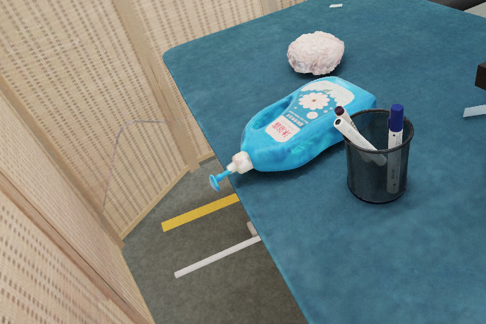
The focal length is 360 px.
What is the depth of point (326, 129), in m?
0.56
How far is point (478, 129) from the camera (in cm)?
56.6
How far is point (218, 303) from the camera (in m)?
1.21
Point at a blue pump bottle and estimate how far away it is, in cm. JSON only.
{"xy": [279, 133], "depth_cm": 55.0}
